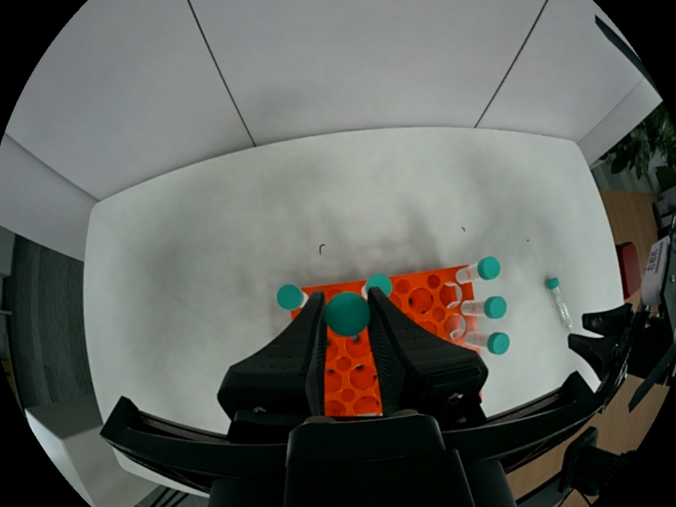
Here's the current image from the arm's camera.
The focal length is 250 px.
Input: Farther one, point x=551, y=377 or point x=598, y=220?
Output: point x=598, y=220
Input: Quick one: the test tube at x=568, y=326 nearer the lens than point x=515, y=144?
Output: Yes
Input: Determine the distance from the test tube at x=568, y=326 to point x=207, y=196. I need it in m. Leave out the unit.
Output: 0.641
Input: Please compute the straight-line distance between point x=598, y=220 and point x=170, y=181. I need it in m. Leave out the unit.
Output: 0.892
Input: Please tell me the depth of point x=207, y=196 as seen from the camera. I need it in m. Leave out the unit.
Output: 0.343
Input: How far is point x=551, y=377 away from point x=383, y=94, in m? Leave out the unit.
Output: 0.539
